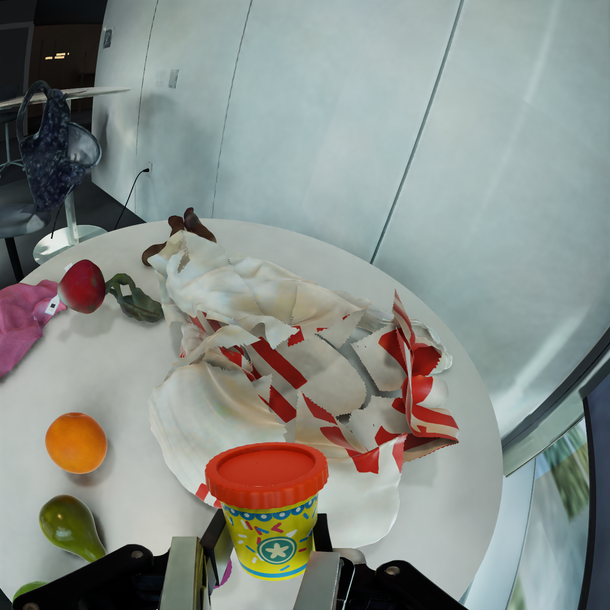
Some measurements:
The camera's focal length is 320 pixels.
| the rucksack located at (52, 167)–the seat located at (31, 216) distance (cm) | 21 |
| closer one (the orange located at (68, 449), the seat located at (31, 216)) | orange |
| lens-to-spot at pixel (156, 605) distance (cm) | 7 |
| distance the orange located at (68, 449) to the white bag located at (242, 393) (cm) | 21 |
